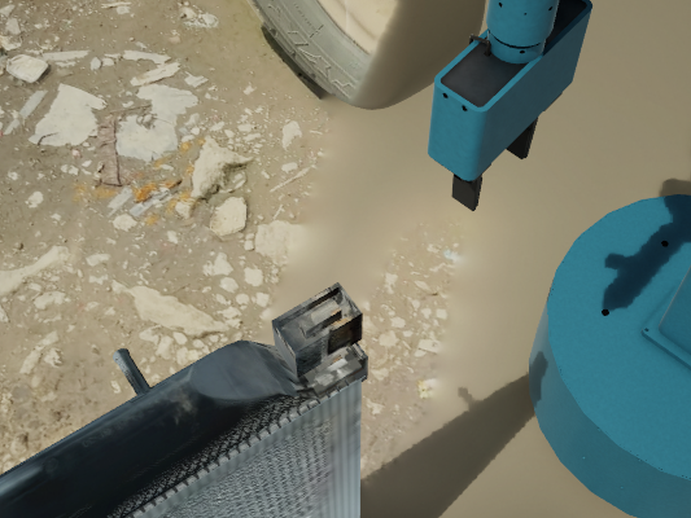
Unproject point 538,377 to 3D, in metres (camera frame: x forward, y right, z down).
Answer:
(1.857, 0.344, 0.212)

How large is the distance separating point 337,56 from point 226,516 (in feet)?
4.086

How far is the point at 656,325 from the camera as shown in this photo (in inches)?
68.86

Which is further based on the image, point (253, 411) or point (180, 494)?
point (180, 494)

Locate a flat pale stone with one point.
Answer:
[231, 210]

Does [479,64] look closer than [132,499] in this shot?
Yes

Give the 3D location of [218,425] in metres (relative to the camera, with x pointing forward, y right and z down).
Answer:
(0.883, -0.106, 0.139)

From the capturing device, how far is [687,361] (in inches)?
67.47

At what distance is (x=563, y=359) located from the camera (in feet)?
5.681

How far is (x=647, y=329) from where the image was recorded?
1749mm

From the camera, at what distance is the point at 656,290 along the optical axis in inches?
70.78

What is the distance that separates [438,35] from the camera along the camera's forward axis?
1.901 m

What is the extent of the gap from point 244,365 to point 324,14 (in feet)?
4.309

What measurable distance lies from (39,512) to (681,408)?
1.161 m

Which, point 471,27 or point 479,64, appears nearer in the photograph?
point 479,64

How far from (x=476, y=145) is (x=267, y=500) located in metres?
0.524

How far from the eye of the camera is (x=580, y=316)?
5.817 ft

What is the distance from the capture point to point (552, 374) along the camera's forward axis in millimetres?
1761
